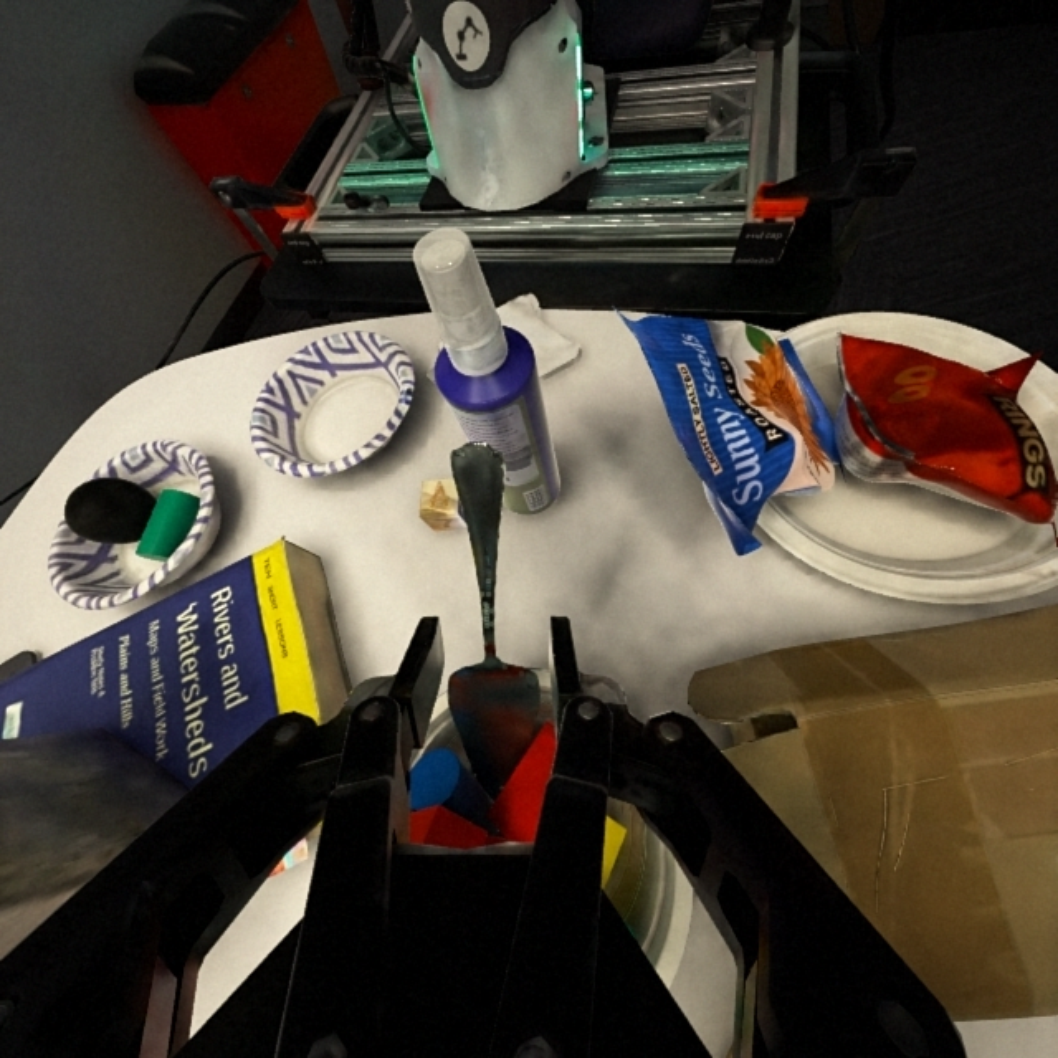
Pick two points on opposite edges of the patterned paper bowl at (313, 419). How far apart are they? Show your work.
True size ≈ 14.9 cm
Opposite edges: (270, 467), (395, 342)
Size in pixels = sqrt((395 - 270)^2 + (467 - 342)^2) = 177 px
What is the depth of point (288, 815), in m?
0.099
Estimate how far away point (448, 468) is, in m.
0.343
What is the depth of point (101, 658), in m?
0.279
